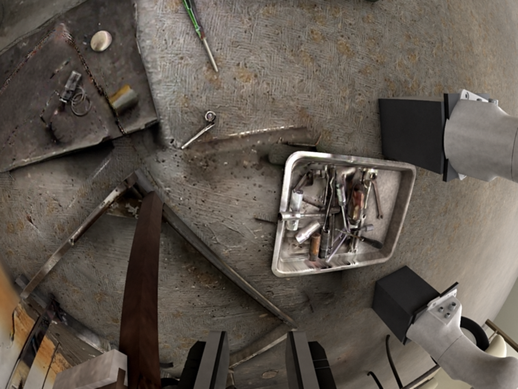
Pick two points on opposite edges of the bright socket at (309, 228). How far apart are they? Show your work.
True size: about 6.2 cm
Edges: (296, 239), (318, 222)
Size in the image = sqrt((318 - 296)^2 + (239 - 222)^2) = 28 px
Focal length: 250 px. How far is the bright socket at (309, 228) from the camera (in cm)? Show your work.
Depth = focal length * true size / size in the image = 250 * 6.2 / 28 = 55.4 cm
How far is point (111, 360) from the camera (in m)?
0.141
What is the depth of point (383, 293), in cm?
67.5
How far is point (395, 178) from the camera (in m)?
0.592
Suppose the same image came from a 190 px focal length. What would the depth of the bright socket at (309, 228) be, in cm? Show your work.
Depth = focal length * true size / size in the image = 190 * 6.2 / 28 = 42.1 cm
